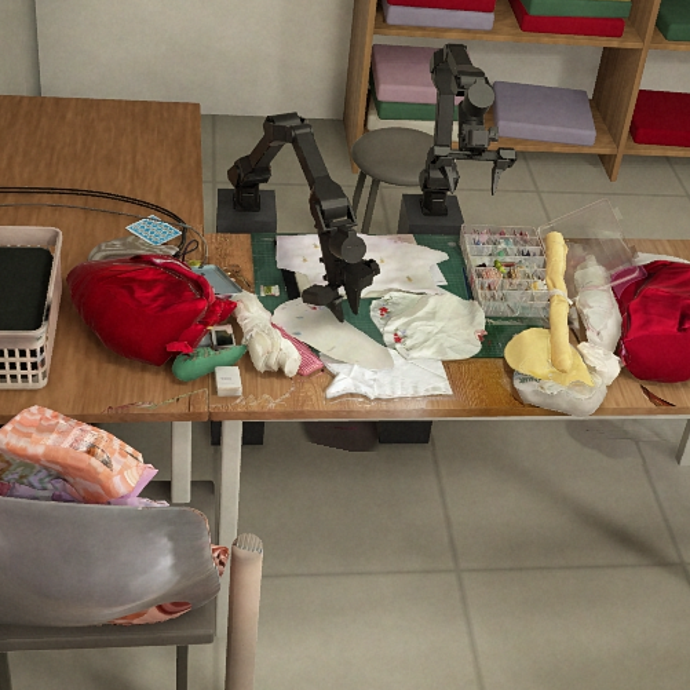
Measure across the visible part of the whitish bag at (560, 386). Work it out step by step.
Physical size ≈ 18.9 cm
Endpoints: (513, 374), (603, 398)
Size in pixels = √((603 − 513)² + (398 − 374)²) = 93 px
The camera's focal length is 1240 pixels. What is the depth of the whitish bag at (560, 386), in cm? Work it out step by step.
Depth = focal length × physical size / size in pixels = 1240 × 18.9 / 93 = 252.0 cm
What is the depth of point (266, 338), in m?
2.51
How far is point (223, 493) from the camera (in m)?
2.59
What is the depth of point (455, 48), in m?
2.84
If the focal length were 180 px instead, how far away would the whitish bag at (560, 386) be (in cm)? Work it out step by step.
Depth = focal length × physical size / size in pixels = 180 × 18.9 / 93 = 36.6 cm
